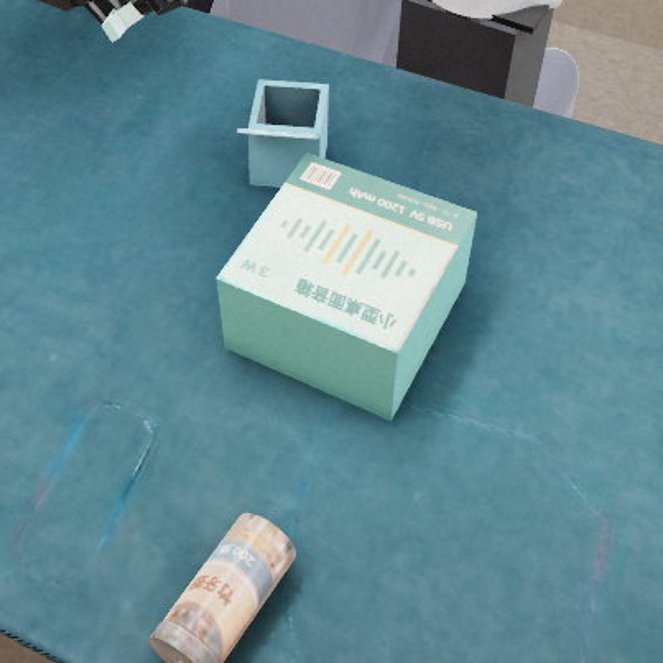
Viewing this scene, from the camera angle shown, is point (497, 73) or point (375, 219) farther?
point (497, 73)

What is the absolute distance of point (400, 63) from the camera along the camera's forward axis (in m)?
1.375

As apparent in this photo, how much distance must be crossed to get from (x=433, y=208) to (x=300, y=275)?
0.135m

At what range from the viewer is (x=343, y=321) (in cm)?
89.8

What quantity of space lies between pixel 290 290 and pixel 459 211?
0.547 feet

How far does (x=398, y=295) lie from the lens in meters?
0.915

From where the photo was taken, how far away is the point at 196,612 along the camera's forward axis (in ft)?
2.646

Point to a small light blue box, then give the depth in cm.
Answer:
(287, 119), 112.4 cm

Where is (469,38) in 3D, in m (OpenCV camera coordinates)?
(0.159, -0.336, 1.296)

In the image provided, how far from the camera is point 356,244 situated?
3.100 ft

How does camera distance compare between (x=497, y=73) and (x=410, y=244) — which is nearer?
(x=410, y=244)

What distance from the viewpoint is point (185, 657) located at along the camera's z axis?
79.2 centimetres

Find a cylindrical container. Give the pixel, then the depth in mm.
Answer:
(217, 581), 821 mm

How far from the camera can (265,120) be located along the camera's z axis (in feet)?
3.702

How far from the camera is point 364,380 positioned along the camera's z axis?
3.064 ft

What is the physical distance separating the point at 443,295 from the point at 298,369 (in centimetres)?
13.8

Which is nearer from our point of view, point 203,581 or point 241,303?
point 203,581

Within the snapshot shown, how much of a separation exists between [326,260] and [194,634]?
0.315 metres

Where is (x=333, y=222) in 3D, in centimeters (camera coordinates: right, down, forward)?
(0.2, -9.2, 95.8)
